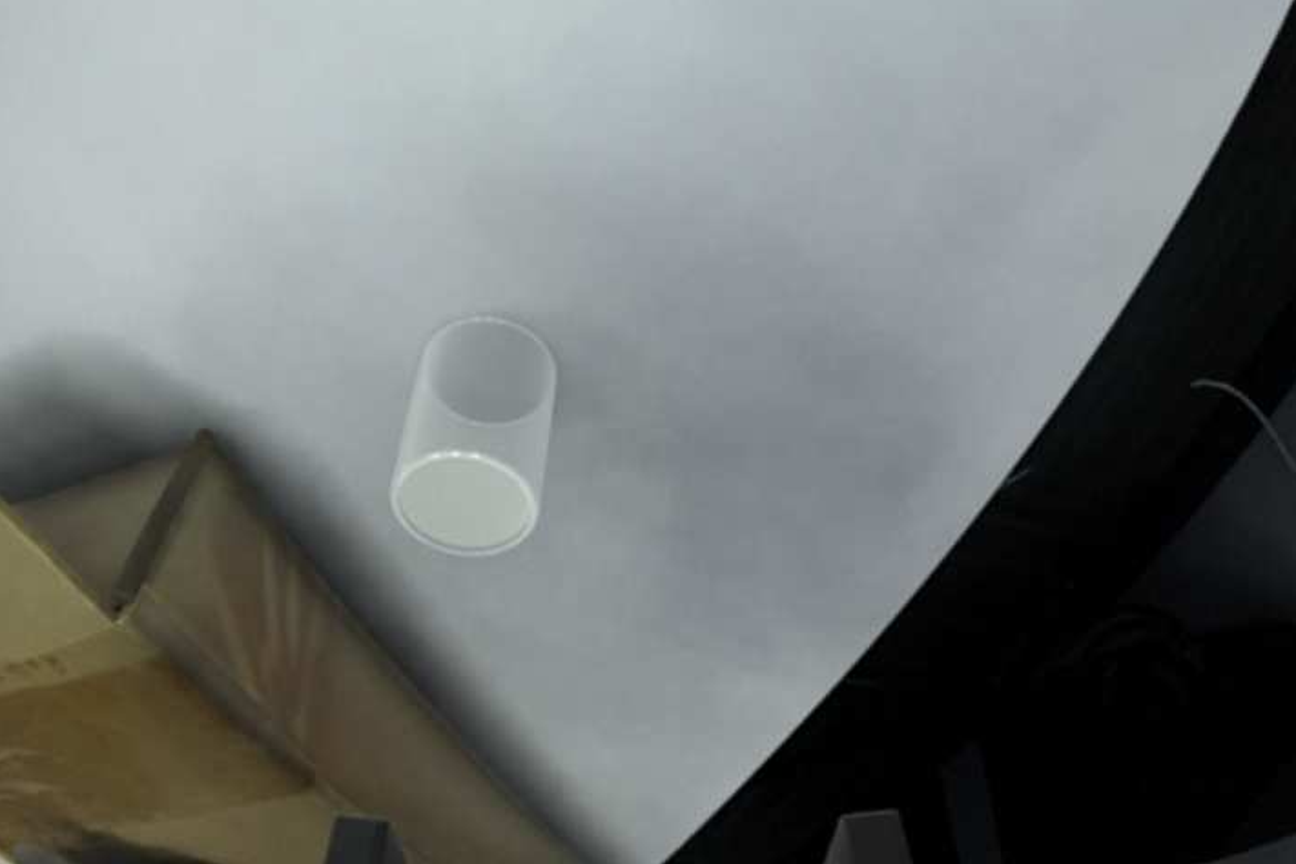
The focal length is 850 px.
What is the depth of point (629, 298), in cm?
13.9
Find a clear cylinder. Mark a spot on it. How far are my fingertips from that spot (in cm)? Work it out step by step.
Where the fingertips would meet: pixel (618, 846), depth ≈ 9.8 cm
Clear cylinder: pixel (456, 400), depth ≈ 12.3 cm
Ahead = object depth - fingertip depth = 12.3 - 9.8 = 2.5 cm
Right of the fingertips ≈ -2.4 cm
Down from the fingertips ≈ -5.7 cm
Distance = √(ahead² + right² + down²) = √(2.5² + (-2.4)² + (-5.7)²) = 6.7 cm
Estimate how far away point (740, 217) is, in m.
0.130
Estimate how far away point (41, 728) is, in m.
0.134
